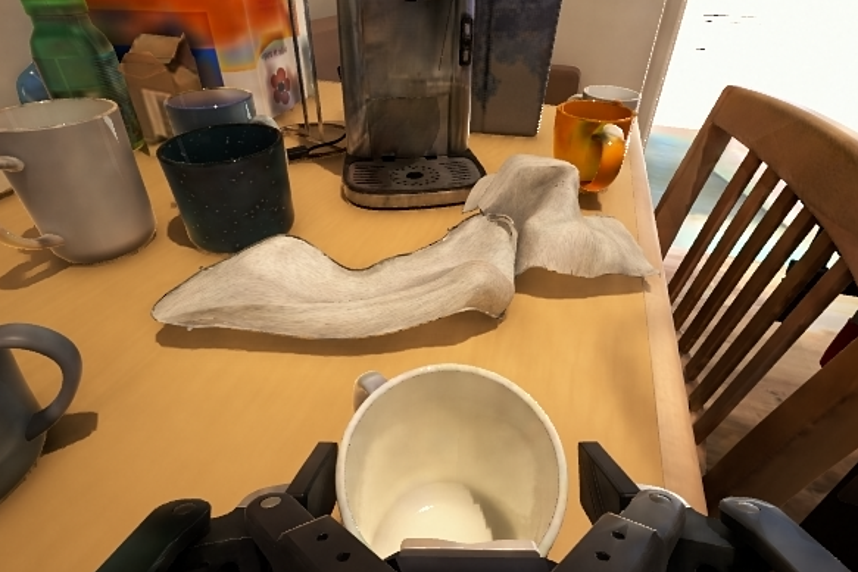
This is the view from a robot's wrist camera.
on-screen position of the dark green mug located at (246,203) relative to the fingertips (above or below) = Above.
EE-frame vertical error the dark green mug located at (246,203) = Up by 13 cm.
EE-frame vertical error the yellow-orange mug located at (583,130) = Up by 22 cm.
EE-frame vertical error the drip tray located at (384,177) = Up by 18 cm.
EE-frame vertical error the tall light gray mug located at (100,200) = Up by 13 cm.
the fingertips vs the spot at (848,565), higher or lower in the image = Higher.
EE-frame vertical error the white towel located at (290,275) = Up by 7 cm.
